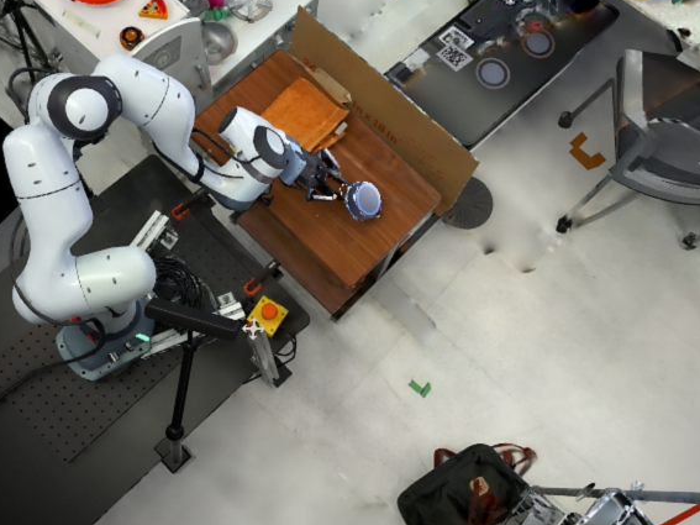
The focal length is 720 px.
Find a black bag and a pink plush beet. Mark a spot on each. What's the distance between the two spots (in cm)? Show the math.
Black bag: pixel (442, 502), depth ≈ 228.4 cm
Pink plush beet: pixel (216, 4), depth ≈ 223.6 cm
Offset across the image ≈ 171.8 cm
Depth offset = 228.4 − 223.6 = 4.8 cm
Total distance = √(offset across the image² + depth offset²) = √(171.8² + 4.8²) = 171.9 cm
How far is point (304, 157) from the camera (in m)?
1.620
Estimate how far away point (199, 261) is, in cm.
177.9
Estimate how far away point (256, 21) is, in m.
2.269
